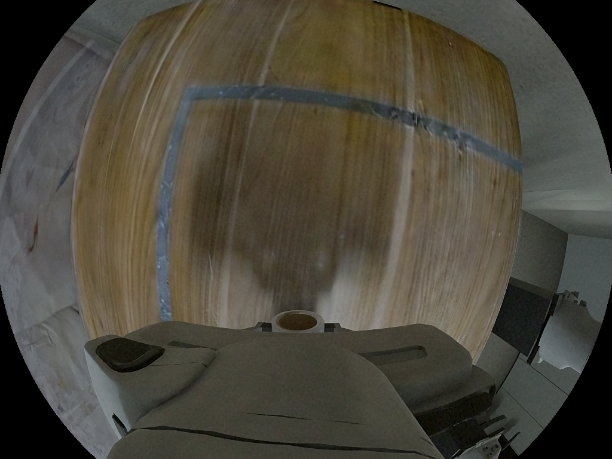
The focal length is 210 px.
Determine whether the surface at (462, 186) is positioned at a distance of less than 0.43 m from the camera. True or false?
true
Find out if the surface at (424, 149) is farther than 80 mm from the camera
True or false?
true
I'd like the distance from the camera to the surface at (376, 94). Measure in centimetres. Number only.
19.7
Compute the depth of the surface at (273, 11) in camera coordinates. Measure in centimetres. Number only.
18.6
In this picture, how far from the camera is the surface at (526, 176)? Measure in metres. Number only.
0.564
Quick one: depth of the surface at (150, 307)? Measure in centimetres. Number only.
22.2
